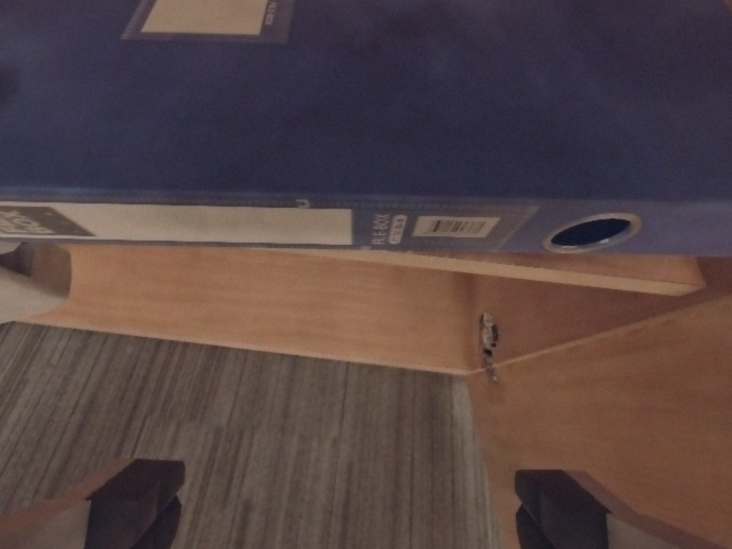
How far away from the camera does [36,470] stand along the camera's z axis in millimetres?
560

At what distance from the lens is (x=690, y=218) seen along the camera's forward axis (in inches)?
4.15

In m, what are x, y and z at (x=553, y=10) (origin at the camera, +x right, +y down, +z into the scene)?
(0.079, -0.114, 0.127)

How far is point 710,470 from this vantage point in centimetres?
20.7

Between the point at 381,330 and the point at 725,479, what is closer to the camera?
the point at 725,479

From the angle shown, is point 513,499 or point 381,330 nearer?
point 513,499

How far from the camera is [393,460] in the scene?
1.946ft

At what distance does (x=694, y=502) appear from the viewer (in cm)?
22.0

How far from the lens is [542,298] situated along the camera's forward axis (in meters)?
0.37

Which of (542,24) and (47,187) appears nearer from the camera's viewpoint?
(47,187)

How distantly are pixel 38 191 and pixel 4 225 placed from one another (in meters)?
0.04

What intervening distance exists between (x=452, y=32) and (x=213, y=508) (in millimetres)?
682

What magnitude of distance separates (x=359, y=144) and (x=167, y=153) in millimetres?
60

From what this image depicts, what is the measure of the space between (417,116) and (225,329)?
0.55m

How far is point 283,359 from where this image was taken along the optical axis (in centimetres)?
63.5

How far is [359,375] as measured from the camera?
2.077ft

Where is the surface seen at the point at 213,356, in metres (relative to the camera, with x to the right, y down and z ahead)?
(-0.286, 0.140, 0.630)
